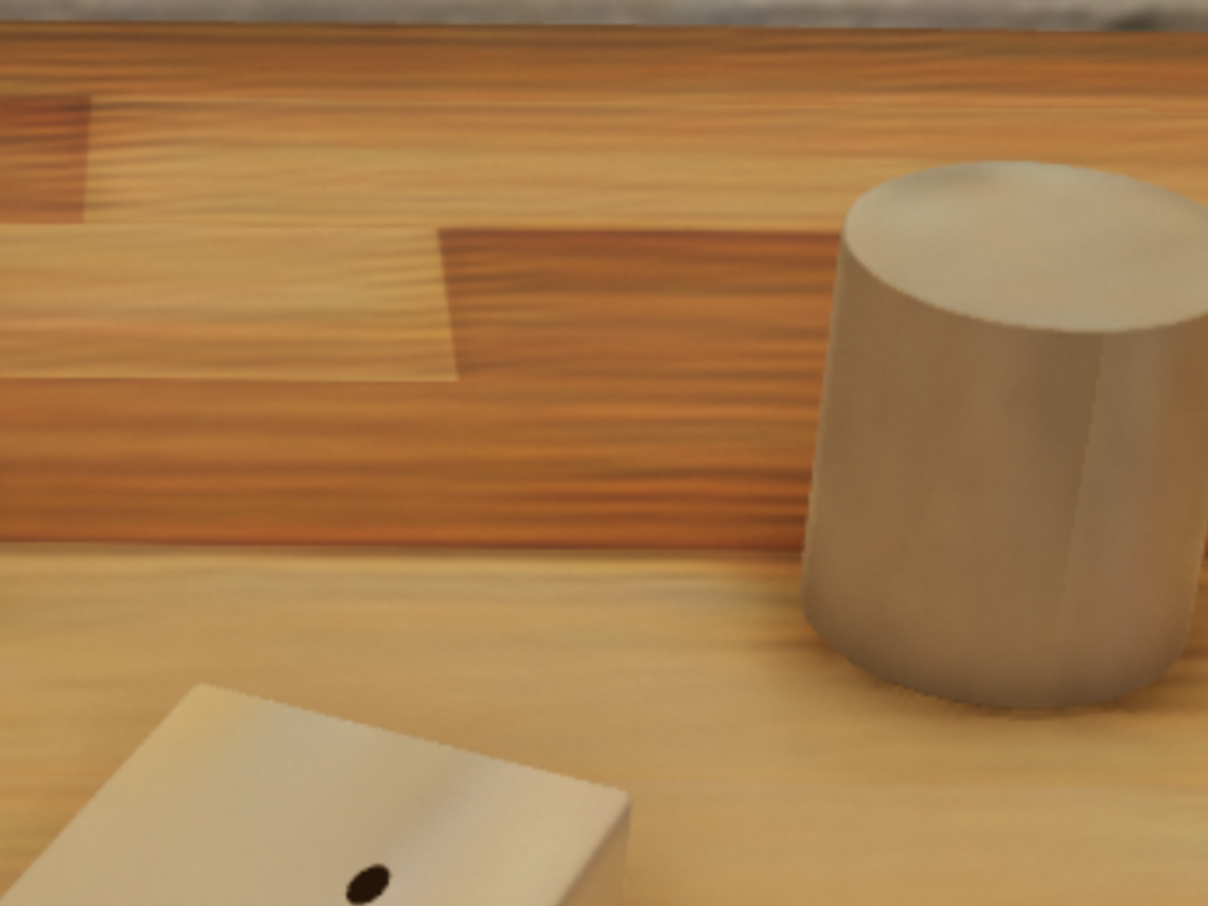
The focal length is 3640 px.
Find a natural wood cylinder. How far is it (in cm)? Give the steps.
Location: (992, 456)
Endpoints: (993, 705), (1057, 164)
Apparent span = sqrt((1057 - 993)^2 + (705 - 164)^2) = 545 px
Physical span: about 3.9 cm
Depth = focal length * physical span / apparent span = 3640 * 3.9 / 545 = 26.0 cm
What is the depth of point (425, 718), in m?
0.25
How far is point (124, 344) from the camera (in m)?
0.30
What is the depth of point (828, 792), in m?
0.25
